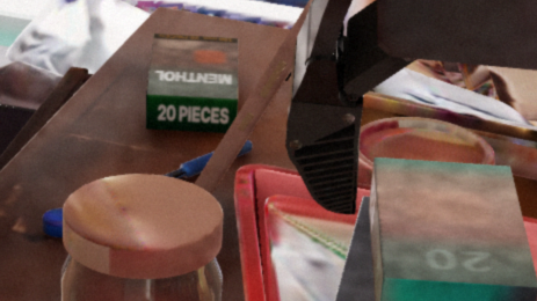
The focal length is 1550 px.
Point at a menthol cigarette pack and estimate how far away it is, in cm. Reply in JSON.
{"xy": [210, 70], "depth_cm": 95.7}
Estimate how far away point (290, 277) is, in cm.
59.6
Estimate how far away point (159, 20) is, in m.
1.08
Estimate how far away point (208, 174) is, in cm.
77.5
